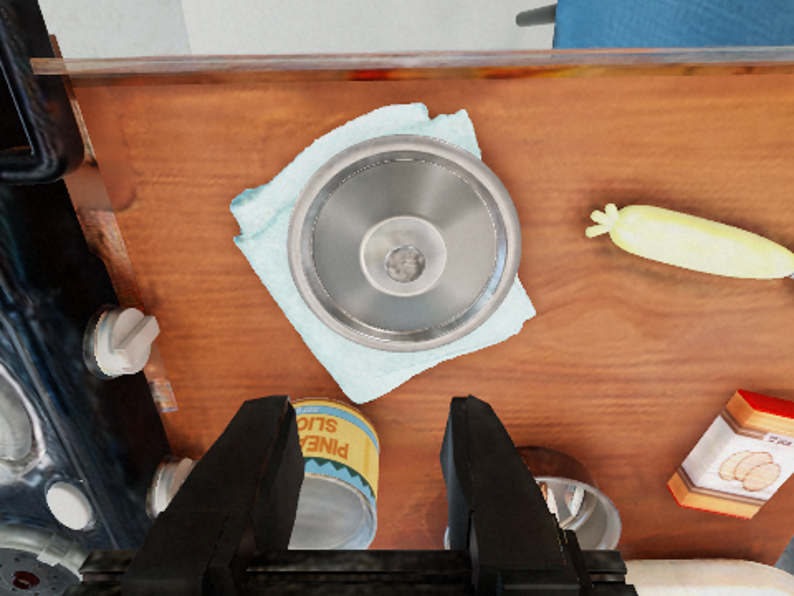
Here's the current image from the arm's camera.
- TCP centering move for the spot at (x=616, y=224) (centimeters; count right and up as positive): +9.4, +2.6
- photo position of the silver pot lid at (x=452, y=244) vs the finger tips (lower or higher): higher
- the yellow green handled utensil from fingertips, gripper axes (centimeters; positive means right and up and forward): +13.9, +1.3, +8.7
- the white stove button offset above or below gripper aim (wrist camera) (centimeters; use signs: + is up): -9.8
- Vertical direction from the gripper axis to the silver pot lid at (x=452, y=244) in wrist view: up
